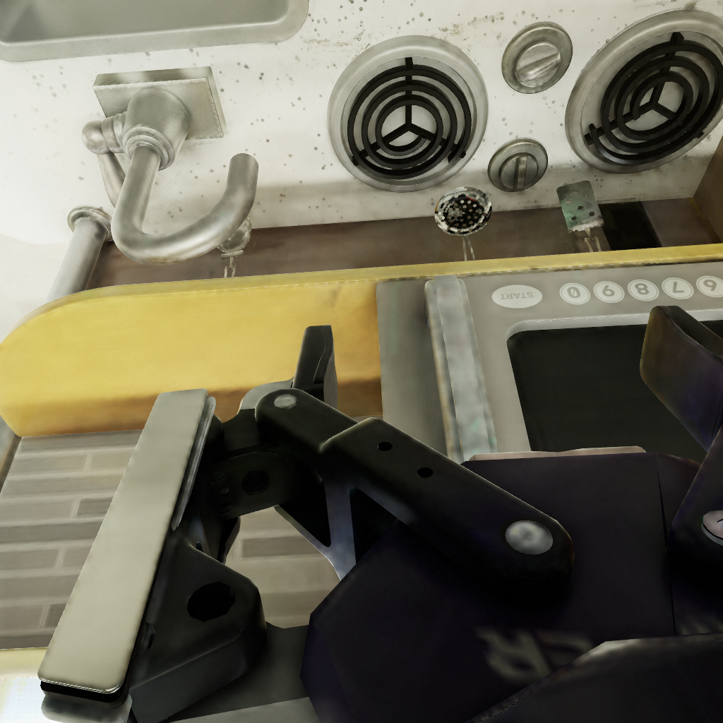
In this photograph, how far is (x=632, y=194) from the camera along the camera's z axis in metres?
0.553

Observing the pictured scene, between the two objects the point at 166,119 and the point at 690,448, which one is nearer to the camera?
the point at 690,448

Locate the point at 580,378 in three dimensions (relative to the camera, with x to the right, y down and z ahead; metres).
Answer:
(0.100, 0.008, 0.260)

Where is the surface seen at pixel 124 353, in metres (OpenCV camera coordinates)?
(-0.139, -0.005, 0.336)

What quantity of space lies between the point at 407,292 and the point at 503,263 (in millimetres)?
53

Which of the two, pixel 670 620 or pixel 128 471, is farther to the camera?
pixel 128 471

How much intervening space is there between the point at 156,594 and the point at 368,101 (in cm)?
46.3

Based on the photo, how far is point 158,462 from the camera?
9.3 centimetres

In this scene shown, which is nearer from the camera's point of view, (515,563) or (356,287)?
(515,563)

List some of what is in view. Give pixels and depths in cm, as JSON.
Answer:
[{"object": "utensil", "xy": [451, 200], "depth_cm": 47.9}, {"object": "spatula", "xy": [584, 224], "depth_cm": 45.8}, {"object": "tap spout", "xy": [244, 174], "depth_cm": 36.2}, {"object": "hob knob", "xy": [522, 164], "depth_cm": 50.3}]

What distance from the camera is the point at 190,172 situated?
52.1 centimetres

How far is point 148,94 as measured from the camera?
1.415ft

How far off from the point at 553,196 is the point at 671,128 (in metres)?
0.110

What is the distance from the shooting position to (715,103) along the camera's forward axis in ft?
1.522

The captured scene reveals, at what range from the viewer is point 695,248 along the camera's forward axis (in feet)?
0.961

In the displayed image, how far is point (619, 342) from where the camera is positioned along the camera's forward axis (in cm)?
27.1

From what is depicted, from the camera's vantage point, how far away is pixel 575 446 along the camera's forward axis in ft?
0.788

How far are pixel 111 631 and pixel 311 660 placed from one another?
0.078ft
